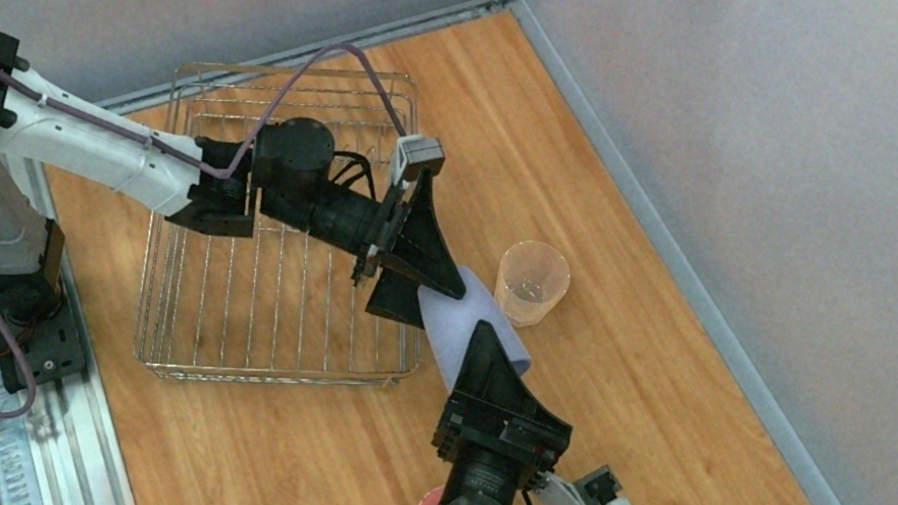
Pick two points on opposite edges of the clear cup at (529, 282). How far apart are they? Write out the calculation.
Actual size ~ 8.3 cm
Endpoints: (503, 256), (553, 306)
Size in the image = sqrt((553 - 503)**2 + (306 - 256)**2) = 71 px
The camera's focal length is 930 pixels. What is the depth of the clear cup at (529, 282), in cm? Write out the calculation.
Distance = focal length * actual size / size in the image = 930 * 8.3 / 71 = 108.7 cm
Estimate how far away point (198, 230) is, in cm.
86.7
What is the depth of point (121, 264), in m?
1.150
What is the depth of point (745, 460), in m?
1.096
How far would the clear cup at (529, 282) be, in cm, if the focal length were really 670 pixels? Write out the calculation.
Distance = focal length * actual size / size in the image = 670 * 8.3 / 71 = 78.3 cm
